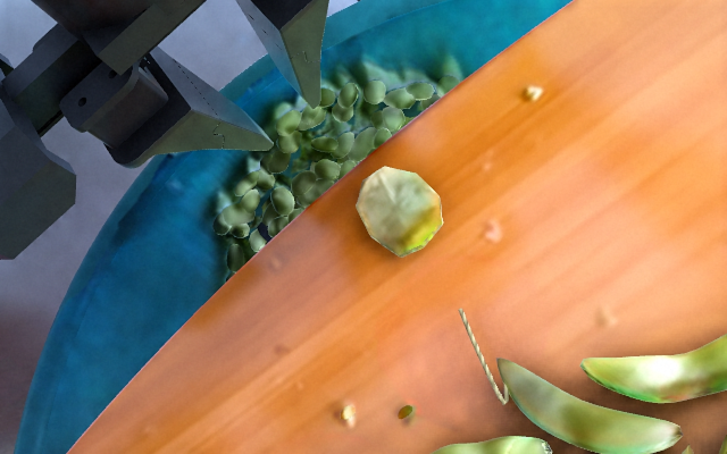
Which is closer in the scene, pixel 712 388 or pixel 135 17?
pixel 712 388

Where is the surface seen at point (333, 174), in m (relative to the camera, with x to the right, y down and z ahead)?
(-0.015, -0.026, 0.380)

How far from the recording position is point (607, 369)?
0.614 ft

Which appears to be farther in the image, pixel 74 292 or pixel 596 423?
pixel 74 292

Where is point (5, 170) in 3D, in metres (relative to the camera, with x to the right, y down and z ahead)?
(-0.099, -0.016, 0.212)

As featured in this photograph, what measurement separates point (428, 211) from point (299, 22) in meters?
0.070

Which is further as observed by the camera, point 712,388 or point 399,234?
point 399,234

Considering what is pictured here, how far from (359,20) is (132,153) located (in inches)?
5.84

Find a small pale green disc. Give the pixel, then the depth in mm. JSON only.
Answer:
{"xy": [394, 210], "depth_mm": 228}

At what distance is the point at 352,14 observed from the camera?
0.346 metres

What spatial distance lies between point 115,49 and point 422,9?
6.67 inches

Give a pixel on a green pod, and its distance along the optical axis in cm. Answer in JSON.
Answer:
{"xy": [652, 434], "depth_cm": 17.7}

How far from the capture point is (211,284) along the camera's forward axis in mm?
392

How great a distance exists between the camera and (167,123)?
23.2 centimetres

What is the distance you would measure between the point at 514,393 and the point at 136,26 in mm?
137

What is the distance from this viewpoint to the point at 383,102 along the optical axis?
37.3 centimetres

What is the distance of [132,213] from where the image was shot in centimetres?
35.9

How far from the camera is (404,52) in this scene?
0.353m

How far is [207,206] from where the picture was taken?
375 millimetres
